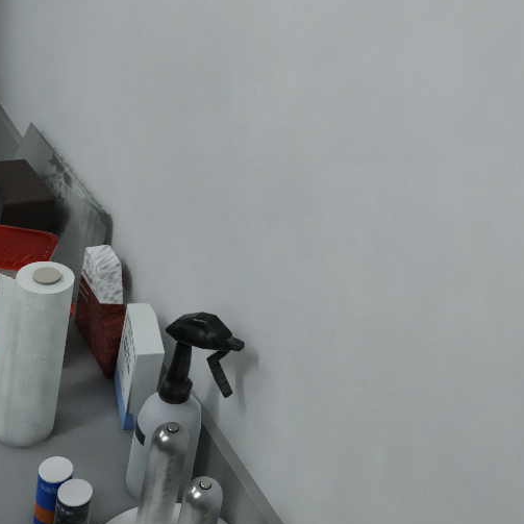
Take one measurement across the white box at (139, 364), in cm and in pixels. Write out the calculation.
Actual span: about 18.9 cm
Edge pixels: (127, 430), (150, 306)
Apparent span = sqrt((150 - 127)^2 + (430 - 306)^2) = 126 px
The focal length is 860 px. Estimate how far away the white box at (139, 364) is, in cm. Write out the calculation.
Depth = focal length * actual span / apparent span = 860 * 18.9 / 126 = 129.0 cm
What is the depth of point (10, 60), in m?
1.891
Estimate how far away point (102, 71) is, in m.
1.477
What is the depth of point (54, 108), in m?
1.685
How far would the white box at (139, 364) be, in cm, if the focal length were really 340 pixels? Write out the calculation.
Depth = focal length * actual span / apparent span = 340 * 18.9 / 126 = 51.0 cm
